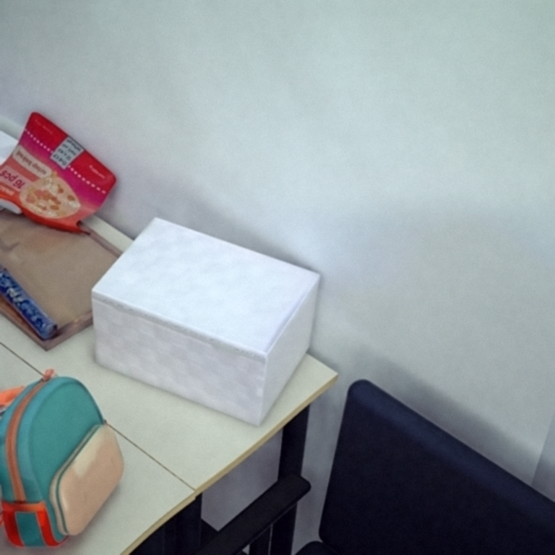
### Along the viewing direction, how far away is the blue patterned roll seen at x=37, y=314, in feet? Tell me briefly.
7.9 feet from the camera.

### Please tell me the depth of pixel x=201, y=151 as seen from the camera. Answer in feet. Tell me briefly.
Maybe 7.9 feet.

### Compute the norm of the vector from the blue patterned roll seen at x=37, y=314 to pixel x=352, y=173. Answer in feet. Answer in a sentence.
I'd say 2.2 feet.

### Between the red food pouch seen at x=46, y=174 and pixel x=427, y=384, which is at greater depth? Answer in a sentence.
The red food pouch seen at x=46, y=174 sits farther back.

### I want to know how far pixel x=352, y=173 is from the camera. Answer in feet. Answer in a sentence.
Pixel x=352, y=173 sits about 7.1 feet away.

